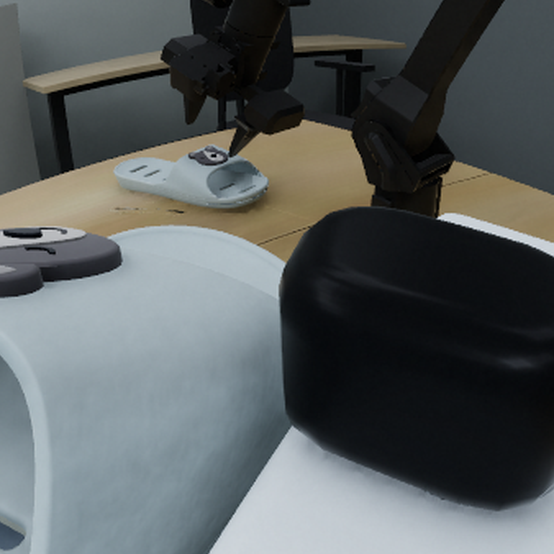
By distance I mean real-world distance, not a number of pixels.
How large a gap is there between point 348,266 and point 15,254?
6.0 cm

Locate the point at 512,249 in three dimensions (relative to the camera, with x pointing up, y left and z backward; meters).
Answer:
(0.004, -0.030, -0.071)

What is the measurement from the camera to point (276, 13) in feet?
1.84

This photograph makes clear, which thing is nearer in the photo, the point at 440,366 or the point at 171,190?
the point at 440,366

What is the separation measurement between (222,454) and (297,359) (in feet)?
0.08

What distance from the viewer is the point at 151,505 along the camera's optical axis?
2.87 inches

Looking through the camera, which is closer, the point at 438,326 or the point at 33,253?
the point at 438,326

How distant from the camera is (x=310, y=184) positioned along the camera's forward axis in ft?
2.47

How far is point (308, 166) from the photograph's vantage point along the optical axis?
82.6 centimetres

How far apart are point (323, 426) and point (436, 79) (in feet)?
1.53

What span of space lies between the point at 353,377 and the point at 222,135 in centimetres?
100.5

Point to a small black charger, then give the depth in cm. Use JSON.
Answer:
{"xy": [449, 320], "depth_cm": 5.7}

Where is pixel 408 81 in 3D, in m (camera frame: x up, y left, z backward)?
(0.180, -0.110, -0.491)

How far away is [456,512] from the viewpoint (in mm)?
64

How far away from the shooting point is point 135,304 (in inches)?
3.41

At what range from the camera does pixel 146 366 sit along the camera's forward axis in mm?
76

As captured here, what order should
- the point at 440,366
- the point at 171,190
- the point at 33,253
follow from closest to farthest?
the point at 440,366 < the point at 33,253 < the point at 171,190

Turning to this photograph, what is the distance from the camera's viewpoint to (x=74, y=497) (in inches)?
2.51
